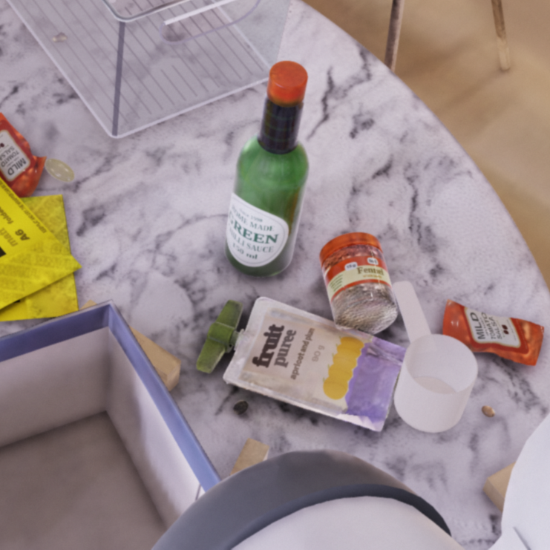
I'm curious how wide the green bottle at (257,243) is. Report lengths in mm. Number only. 47
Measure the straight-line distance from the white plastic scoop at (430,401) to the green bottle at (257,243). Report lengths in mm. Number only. 162
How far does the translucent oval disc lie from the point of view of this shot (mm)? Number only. 1233
